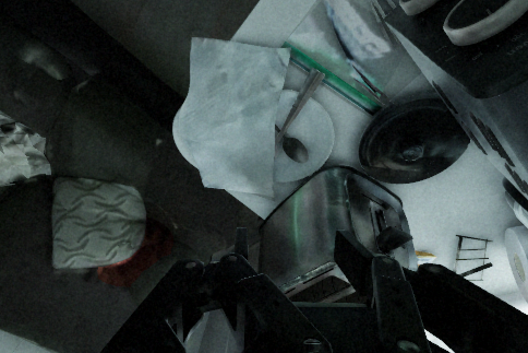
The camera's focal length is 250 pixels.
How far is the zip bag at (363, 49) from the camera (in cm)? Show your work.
Actual size ≈ 16.4 cm
Opposite edges: (309, 9), (408, 83)
Apparent size = √((408 - 309)² + (83 - 9)²) = 124 px
Depth = focal length × actual size / apparent size = 250 × 16.4 / 124 = 33.1 cm
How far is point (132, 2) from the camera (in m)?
1.007
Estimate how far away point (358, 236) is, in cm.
32.8
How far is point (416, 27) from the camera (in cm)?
22.9
